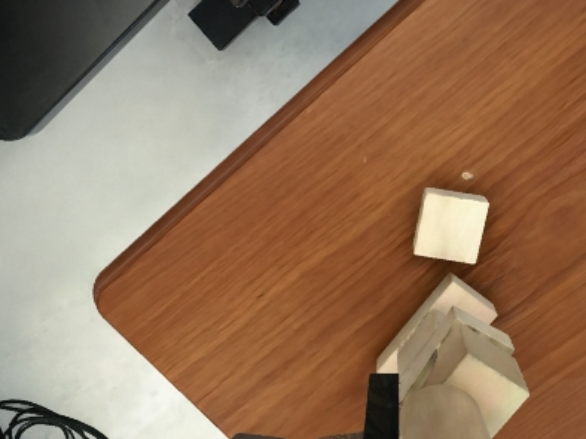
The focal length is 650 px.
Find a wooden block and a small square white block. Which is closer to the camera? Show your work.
Wooden block: pixel (464, 353), depth: about 23.7 cm
Small square white block: pixel (438, 225), depth: about 29.5 cm
Compare the depths: 23.7 < 29.5
Closer: wooden block
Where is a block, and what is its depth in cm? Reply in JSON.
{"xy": [430, 328], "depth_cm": 29.2}
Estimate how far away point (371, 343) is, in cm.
33.1
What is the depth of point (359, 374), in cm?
33.7
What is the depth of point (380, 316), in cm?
32.6
